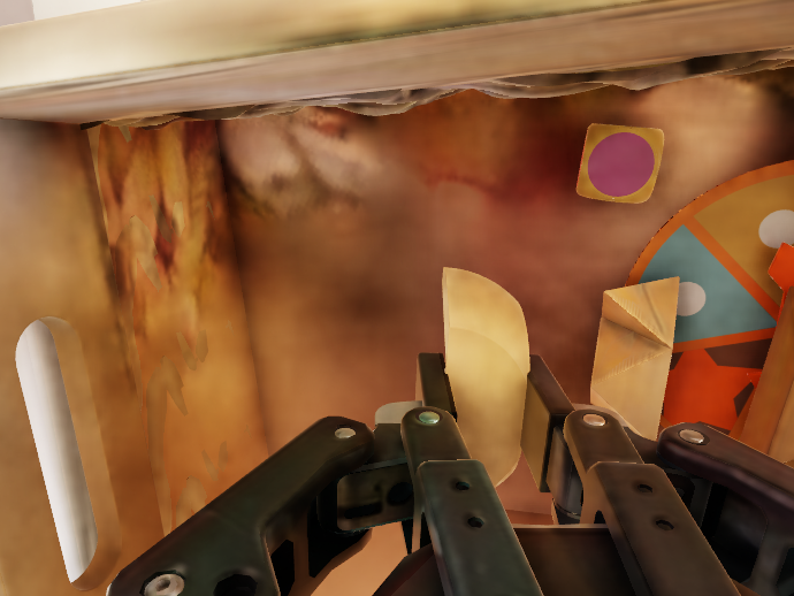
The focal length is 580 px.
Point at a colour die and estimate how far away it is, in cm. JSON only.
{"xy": [607, 153], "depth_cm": 15.6}
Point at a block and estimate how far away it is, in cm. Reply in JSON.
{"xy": [633, 396], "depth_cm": 17.3}
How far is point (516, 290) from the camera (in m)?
0.196
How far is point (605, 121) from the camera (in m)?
0.172
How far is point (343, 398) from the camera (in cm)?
23.1
